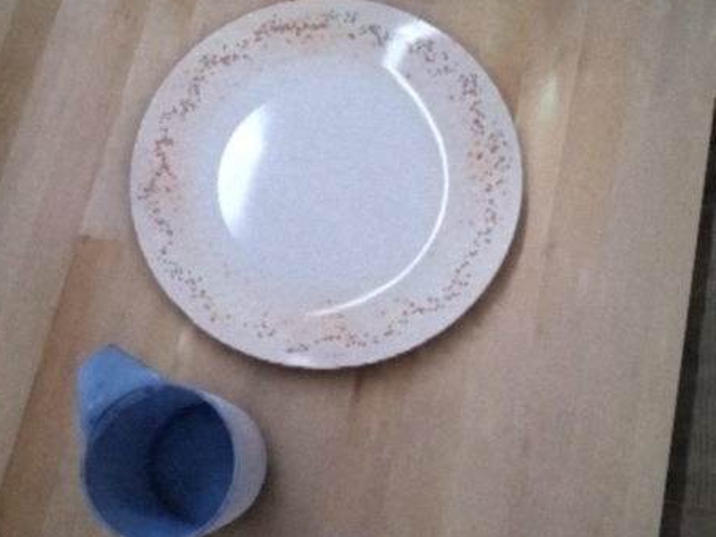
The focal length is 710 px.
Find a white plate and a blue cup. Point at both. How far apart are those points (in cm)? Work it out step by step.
White plate: pixel (271, 127), depth ~ 48.9 cm
Blue cup: pixel (194, 437), depth ~ 44.5 cm
Difference across the image ~ 20.9 cm
Depth difference = 48.9 - 44.5 = 4.4 cm
Straight-line distance = sqrt(difference across the image**2 + depth difference**2) = sqrt(20.9**2 + 4.4**2) = 21.4 cm
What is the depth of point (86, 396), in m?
0.365
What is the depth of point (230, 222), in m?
0.476
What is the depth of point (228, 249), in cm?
47.1
